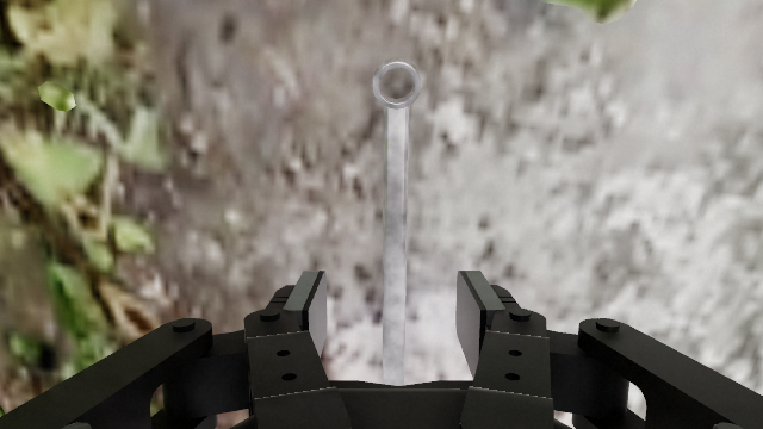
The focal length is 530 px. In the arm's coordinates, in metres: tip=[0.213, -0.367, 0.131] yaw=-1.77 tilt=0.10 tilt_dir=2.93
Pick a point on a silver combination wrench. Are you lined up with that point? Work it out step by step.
Silver combination wrench: pixel (397, 142)
Spot straight below the gripper: (390, 266)
Offset right in the image ≈ 0.002 m
Offset up in the image ≈ 0.045 m
Image right, in the arm's axes = (cos(yaw), sin(yaw)) = (cos(-1.77), sin(-1.77)) = (-0.198, -0.980)
Image up, in the arm's axes = (-sin(yaw), cos(yaw)) = (0.980, -0.198)
Move = offset right × image right + offset up × image up = 0.002 × (-0.198, -0.980) + 0.045 × (0.980, -0.198) = (0.044, -0.011) m
New position = tip + move = (0.213, -0.367) + (0.044, -0.011) = (0.257, -0.378) m
Distance to move = √(0.044² + (-0.011)²) = 0.045 m
Lined up (within 0.02 m)? 0.045 ≥ 0.02, so no
